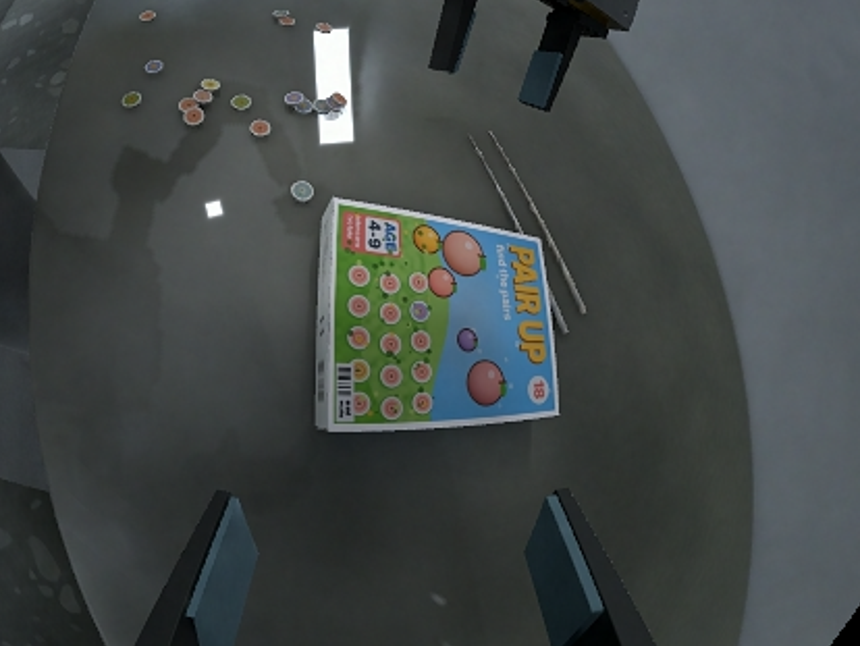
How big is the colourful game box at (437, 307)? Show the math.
Physical span ≈ 15.0 cm
Edges: (437, 216), (437, 427)
Apparent span = 427 - 216 = 211 px
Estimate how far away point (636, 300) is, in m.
0.419
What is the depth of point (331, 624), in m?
0.203
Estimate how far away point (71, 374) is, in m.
0.193
